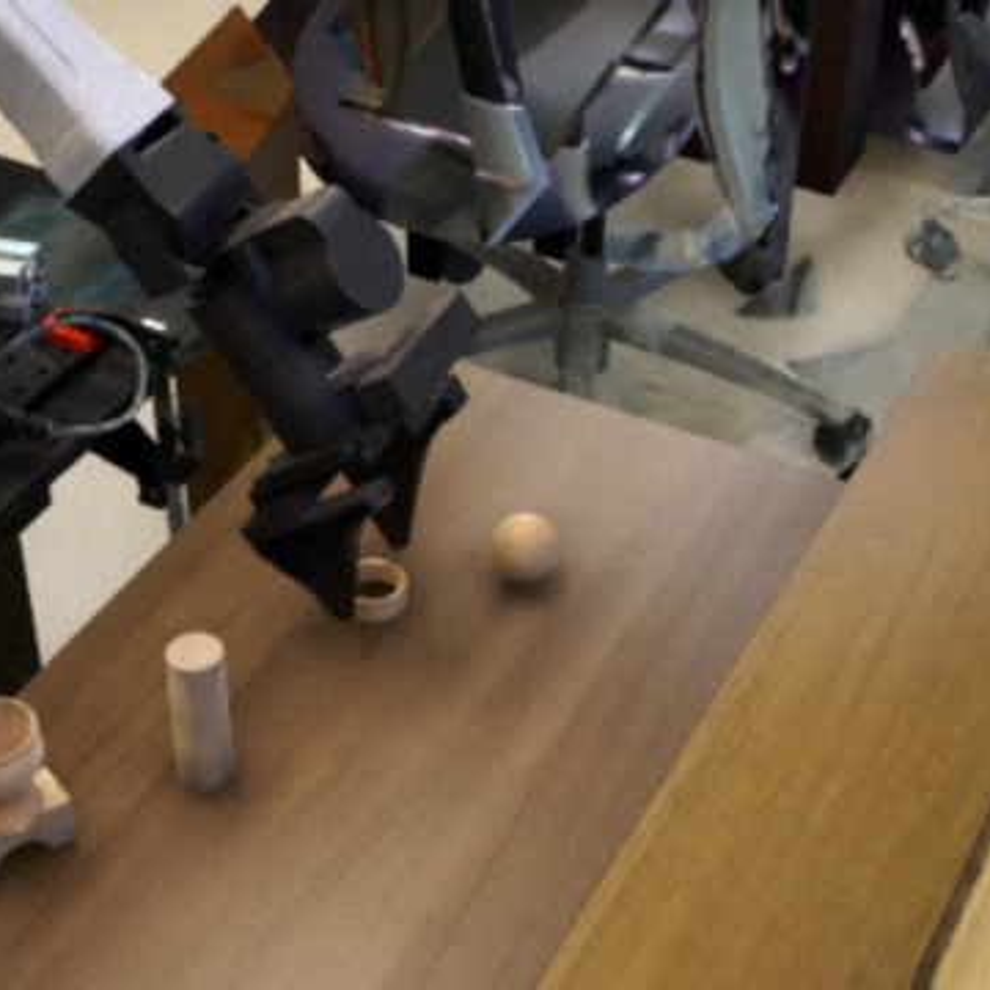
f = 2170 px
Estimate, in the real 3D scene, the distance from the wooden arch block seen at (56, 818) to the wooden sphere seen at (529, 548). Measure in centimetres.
Roughly 32 cm in a straight line.
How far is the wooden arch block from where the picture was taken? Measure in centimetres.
Somewhere near 113 cm.
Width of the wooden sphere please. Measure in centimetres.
About 4 cm, judging by the image.
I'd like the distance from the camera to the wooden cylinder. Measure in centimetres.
Depth: 114 cm.
